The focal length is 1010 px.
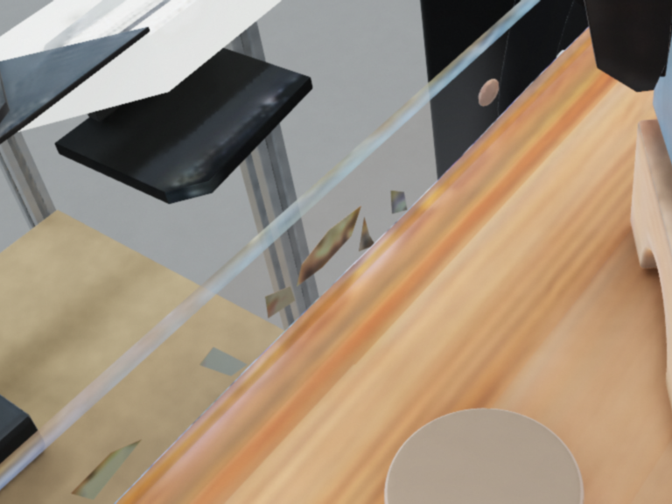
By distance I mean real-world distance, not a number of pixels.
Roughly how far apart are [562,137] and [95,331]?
21.70 inches

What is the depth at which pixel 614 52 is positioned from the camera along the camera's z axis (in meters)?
0.15

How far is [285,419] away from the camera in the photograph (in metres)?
0.20

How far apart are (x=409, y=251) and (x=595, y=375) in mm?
53

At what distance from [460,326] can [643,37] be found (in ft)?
0.26

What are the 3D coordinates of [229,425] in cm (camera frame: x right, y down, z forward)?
(-2.1, 3.4, 20.1)

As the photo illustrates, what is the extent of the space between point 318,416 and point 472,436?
52 millimetres

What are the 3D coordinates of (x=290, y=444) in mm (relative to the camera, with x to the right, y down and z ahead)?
(-9, 37, 196)

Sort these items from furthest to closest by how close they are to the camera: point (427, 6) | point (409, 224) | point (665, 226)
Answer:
point (427, 6) > point (409, 224) > point (665, 226)

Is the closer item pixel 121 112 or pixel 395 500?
pixel 395 500

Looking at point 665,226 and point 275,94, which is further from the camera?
point 275,94

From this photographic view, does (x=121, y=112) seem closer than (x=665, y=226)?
No

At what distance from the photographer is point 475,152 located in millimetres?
251

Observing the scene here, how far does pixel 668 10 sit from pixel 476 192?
3.85 inches

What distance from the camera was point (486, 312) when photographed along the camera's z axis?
212 mm

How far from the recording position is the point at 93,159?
1.035 feet

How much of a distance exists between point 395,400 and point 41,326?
1.971 feet

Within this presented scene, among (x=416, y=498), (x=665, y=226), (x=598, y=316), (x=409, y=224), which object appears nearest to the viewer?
(x=416, y=498)

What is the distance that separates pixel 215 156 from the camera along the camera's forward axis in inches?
12.11

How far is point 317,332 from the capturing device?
0.21m

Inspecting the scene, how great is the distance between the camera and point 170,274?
0.78 m

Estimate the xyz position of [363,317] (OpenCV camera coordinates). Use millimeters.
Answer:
(6, 14, 217)

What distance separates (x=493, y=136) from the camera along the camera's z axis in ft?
0.83
